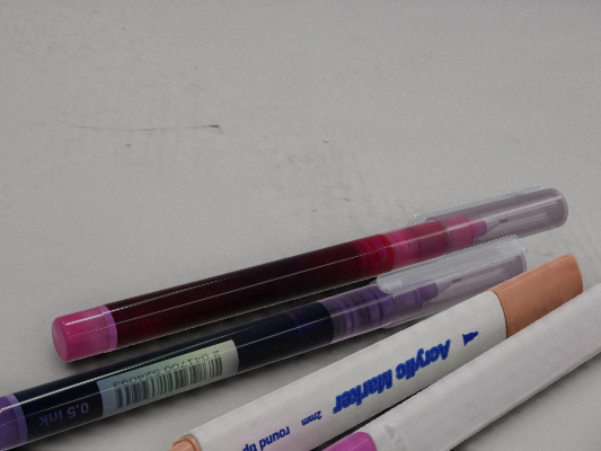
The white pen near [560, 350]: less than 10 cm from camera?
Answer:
Nope
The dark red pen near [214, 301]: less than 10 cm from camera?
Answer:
Nope
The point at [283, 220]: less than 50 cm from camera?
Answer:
Yep
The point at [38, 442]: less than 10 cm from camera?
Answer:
Nope
